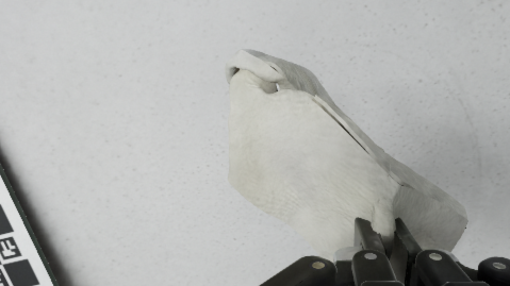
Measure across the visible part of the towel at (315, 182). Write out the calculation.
Actual span ≈ 6.0 cm
Edge pixels: (282, 220), (362, 130)
Span in the image = √((362 − 282)² + (220 − 130)²) = 120 px
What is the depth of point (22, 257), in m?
0.375
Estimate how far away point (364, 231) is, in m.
0.150
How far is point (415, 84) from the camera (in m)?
0.318
